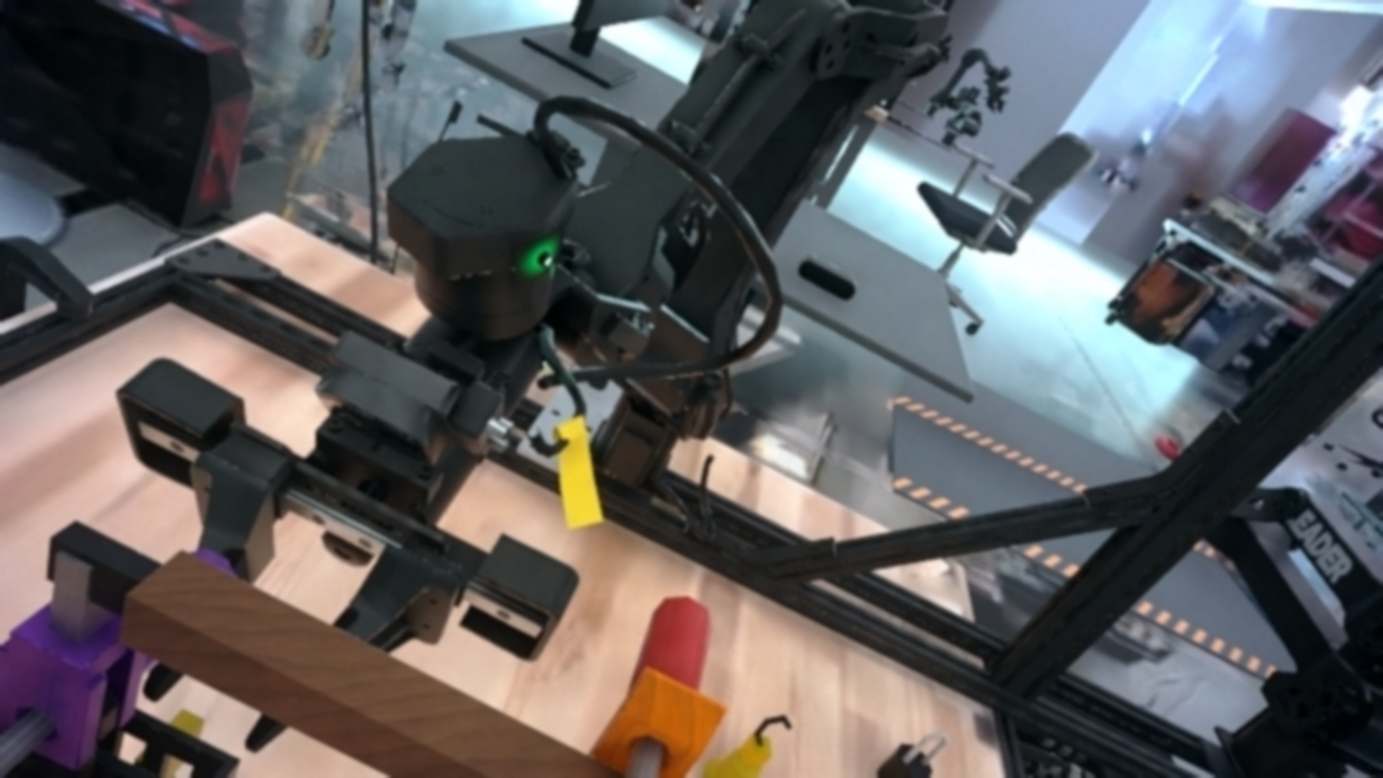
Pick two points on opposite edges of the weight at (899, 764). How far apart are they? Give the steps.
Real size ~ 4.4 cm
Edges: (877, 771), (939, 752)
Size in the image = sqrt((939 - 877)**2 + (771 - 752)**2) = 65 px
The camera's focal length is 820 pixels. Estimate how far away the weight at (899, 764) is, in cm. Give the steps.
Distance from the camera = focal length * real size / size in the image = 820 * 4.4 / 65 = 55.5 cm
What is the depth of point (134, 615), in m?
0.152
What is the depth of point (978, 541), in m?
0.609
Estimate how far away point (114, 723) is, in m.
0.181
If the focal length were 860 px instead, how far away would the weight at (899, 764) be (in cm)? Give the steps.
Distance from the camera = focal length * real size / size in the image = 860 * 4.4 / 65 = 58.2 cm
